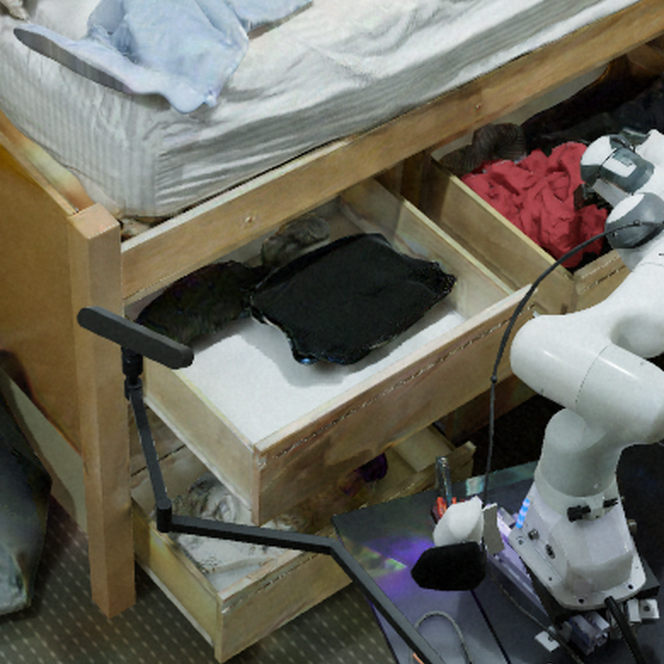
Could you figure out which of the crumpled grey-brown cloth at (288, 242) and the light blue shirt at (118, 45) is farther away? -> crumpled grey-brown cloth
Need depth of the black folded clothing at (363, 295) from the camera. Report lengths in cm. Just the number. -> 366
What is the depth value of the point at (656, 554)? Report lengths in cm. Just the number. -> 313
Work out how far the light blue shirt at (118, 45) is from the black folded clothing at (363, 295). Report lengths in cm. Just the number. -> 73
Seen from the camera, which is farther off, the point at (378, 552) or the point at (150, 518)? -> point at (150, 518)
Say the depth of the point at (237, 278). Report lengths in cm. Just the number. -> 366
how about the point at (515, 123), is it farther than 220 cm from the camera -> yes
What's the 3D distance the point at (515, 123) to the crumpled grey-brown cloth at (288, 242)? Report lengths in cm. Just the number. -> 65
